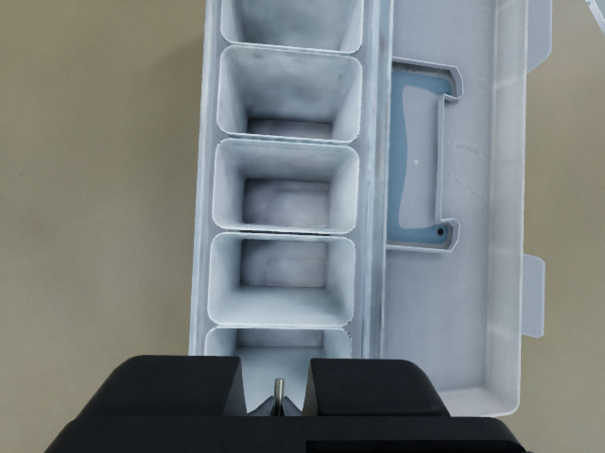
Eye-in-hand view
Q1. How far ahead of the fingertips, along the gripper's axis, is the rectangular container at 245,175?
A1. 143 mm.

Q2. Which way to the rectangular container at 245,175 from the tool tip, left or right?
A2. Left.

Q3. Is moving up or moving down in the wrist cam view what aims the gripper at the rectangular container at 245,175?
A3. Up.

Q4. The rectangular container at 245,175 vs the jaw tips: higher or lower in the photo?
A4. Higher.

